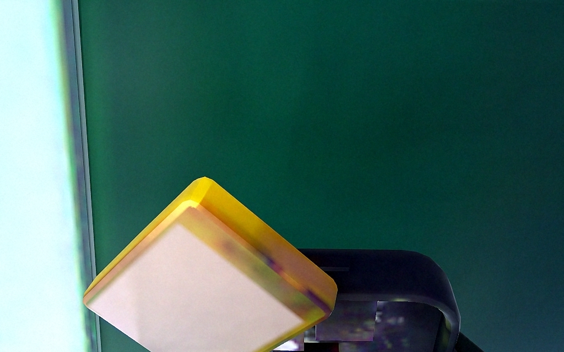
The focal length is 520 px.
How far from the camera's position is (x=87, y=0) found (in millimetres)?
121

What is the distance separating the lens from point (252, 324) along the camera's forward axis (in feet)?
0.252

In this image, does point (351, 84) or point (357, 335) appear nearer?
point (357, 335)

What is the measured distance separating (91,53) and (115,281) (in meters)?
0.071

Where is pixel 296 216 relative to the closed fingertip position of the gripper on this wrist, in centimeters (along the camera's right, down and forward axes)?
(-0.4, -2.5, 4.2)

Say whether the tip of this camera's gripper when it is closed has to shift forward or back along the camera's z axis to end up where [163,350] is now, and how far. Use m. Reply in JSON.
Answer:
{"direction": "back", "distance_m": 0.027}

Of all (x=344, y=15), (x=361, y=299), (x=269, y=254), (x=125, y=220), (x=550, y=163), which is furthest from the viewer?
(x=125, y=220)

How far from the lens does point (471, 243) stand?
6.21 inches

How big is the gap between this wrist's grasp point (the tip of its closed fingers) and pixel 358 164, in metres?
0.051

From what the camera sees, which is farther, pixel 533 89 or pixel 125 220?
pixel 125 220

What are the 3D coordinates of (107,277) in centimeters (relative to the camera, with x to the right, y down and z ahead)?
(-2.6, 1.5, 7.9)

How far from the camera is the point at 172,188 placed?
5.97 inches

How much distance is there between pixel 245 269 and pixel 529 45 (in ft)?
0.299

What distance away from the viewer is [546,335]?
7.10 inches

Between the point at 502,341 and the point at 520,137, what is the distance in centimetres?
8.5

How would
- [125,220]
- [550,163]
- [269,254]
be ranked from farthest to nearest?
[125,220] > [550,163] > [269,254]

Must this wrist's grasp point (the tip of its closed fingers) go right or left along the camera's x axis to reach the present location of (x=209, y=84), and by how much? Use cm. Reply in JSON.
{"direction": "left", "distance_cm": 2.6}

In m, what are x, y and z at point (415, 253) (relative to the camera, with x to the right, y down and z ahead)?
(0.025, 0.015, 0.098)

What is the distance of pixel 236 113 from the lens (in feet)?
0.445

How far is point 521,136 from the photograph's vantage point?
135mm

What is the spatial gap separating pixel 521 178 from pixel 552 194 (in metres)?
0.011

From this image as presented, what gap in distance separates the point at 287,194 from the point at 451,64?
2.23 inches

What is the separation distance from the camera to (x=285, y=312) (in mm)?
74

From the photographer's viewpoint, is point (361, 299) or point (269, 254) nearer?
point (269, 254)

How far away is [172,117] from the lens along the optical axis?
13.8cm

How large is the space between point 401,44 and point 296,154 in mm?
40

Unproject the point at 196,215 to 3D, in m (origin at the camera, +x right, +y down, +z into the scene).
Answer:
(-0.011, 0.005, 0.067)
